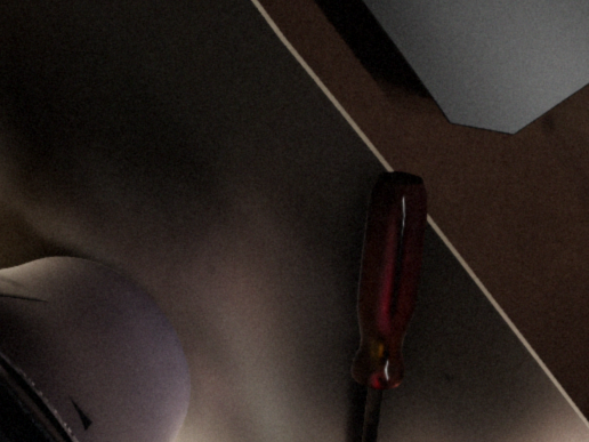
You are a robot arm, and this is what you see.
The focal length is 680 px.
which nearer the spot at pixel (450, 424) vs the screwdriver at pixel (385, 211): the screwdriver at pixel (385, 211)
the tapered round housing at pixel (80, 303) observed depth: 10.4 in
the spot at pixel (174, 262) distance to camera: 12.4 in
line length the screwdriver at pixel (385, 211) to the tapered round housing at pixel (80, 303): 5.1 in
camera proximity the spot at pixel (168, 395) vs the spot at pixel (366, 29): the spot at pixel (168, 395)
